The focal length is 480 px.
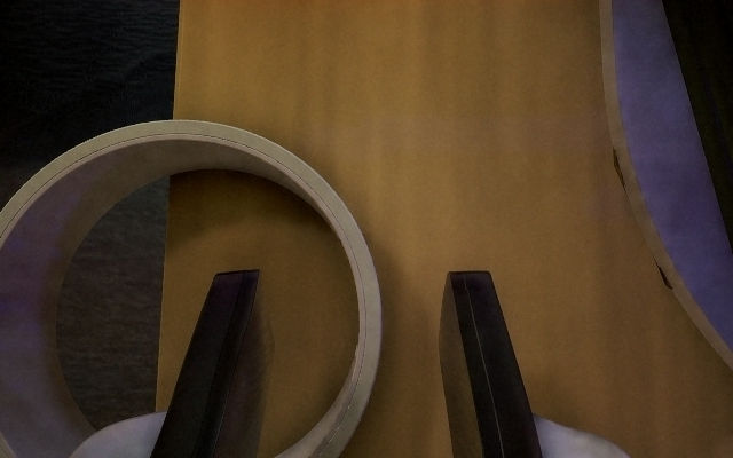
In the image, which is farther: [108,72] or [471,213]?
[108,72]

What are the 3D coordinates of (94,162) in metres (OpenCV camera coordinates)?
(-0.058, -0.014, 0.101)

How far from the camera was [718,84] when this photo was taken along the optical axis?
0.119 meters

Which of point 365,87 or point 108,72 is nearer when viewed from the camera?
point 365,87

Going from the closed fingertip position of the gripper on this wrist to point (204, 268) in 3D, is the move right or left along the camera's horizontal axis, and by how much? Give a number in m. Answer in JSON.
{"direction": "left", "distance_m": 0.039}

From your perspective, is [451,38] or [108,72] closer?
[451,38]

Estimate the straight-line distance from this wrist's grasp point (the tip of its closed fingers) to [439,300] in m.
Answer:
0.040

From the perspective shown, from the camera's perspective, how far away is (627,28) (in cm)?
12.6

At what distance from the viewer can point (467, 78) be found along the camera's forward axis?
0.427ft

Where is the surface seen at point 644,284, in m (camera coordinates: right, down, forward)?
(0.072, 0.014, 0.125)

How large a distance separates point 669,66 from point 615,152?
0.026 metres

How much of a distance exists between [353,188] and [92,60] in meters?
0.993

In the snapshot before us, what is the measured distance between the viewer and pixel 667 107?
0.124 meters

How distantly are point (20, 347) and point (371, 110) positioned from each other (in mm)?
101

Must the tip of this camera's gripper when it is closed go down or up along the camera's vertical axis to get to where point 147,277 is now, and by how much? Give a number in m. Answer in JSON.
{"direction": "down", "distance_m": 0.073}

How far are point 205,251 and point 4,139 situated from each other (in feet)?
3.310

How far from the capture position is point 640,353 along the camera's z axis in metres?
0.123

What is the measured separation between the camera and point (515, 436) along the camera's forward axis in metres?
0.057

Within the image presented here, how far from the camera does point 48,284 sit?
11.6cm

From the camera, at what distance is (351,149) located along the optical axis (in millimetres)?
127

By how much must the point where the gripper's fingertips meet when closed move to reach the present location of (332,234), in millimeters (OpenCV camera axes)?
(-7, -14, 35)

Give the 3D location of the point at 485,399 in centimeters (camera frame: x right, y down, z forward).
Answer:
(1.5, 2.2, 6.1)

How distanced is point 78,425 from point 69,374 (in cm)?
88.3

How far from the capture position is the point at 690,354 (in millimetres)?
123

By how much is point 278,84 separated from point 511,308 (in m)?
0.085
